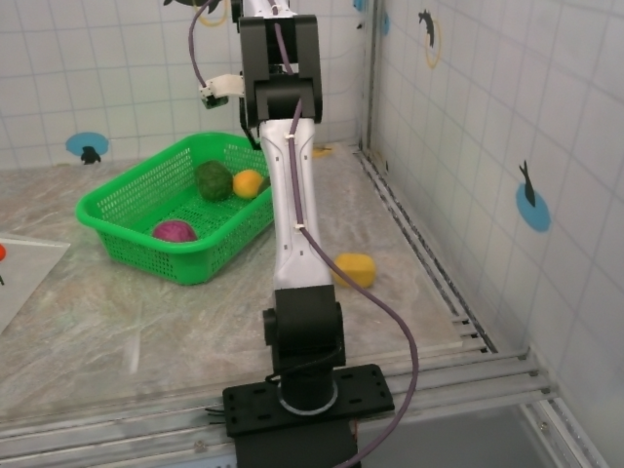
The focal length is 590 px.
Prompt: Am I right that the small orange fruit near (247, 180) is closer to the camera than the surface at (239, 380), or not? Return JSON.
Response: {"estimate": false}

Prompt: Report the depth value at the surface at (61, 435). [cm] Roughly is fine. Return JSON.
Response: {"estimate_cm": 69}

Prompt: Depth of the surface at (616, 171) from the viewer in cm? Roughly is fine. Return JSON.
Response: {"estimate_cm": 60}

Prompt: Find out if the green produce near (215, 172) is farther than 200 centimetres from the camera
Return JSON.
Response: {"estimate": false}

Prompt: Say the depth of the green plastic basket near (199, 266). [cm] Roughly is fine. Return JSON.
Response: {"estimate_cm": 89}

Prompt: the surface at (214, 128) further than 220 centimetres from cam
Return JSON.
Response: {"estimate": false}

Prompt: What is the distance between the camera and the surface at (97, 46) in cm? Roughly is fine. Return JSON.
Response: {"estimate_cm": 120}

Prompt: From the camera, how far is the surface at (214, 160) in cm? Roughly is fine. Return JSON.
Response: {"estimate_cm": 115}

